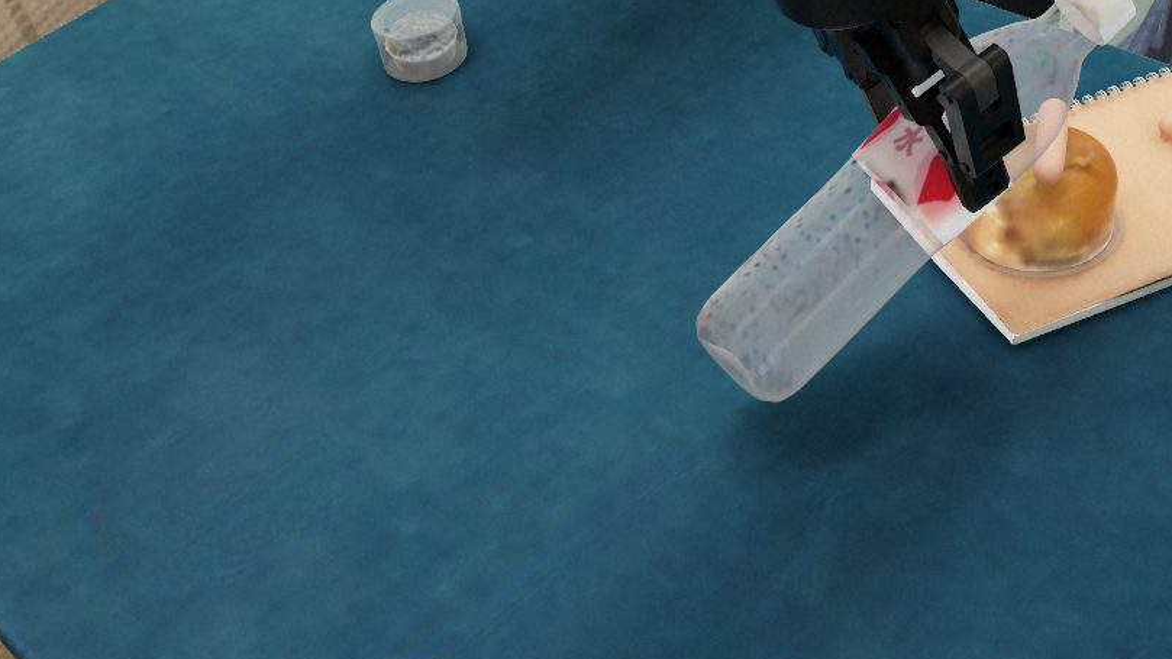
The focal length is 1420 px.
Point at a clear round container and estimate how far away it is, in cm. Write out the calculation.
Pixel: (444, 61)
Endpoints: (384, 65), (466, 44)
Size in the image = √((466 − 384)² + (65 − 44)²) = 85 px
True size ≈ 5.8 cm
Depth = focal length × true size / size in the image = 1420 × 5.8 / 85 = 96.9 cm
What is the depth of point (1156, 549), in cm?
63.7
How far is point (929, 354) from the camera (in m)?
0.735
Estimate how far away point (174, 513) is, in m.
0.748
